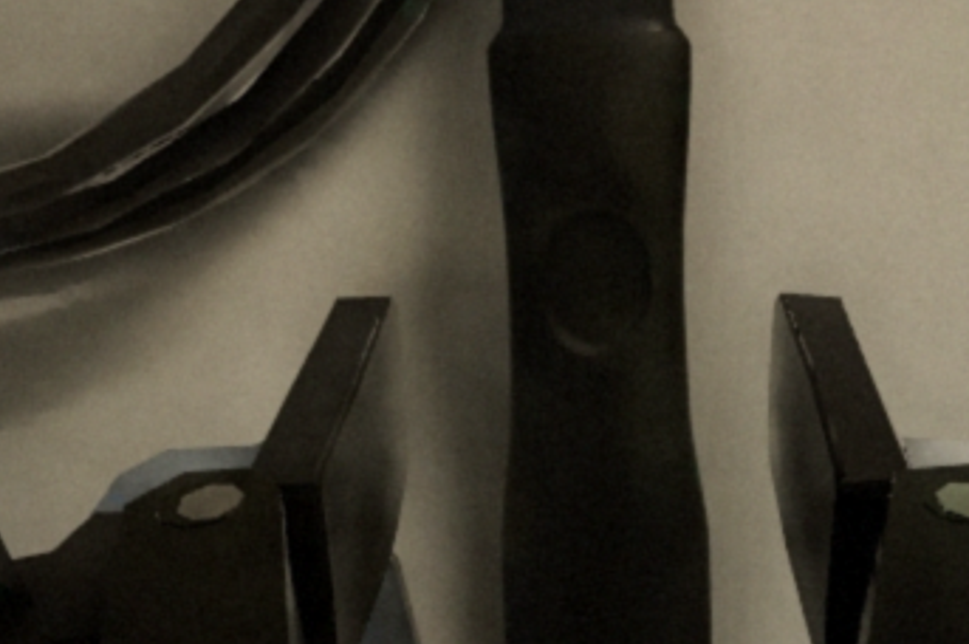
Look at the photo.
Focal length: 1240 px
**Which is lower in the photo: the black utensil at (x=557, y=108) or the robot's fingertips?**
the robot's fingertips

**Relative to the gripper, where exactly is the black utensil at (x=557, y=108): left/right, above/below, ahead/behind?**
0.004 m left, 0.026 m up, 0.015 m forward

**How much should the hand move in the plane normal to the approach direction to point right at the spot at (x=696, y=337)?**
0.015 m right, 0.016 m down

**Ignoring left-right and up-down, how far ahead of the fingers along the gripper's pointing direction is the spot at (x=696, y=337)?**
0.040 m

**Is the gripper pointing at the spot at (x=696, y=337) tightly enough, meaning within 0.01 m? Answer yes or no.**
no

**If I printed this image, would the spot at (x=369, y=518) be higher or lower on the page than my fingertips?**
lower

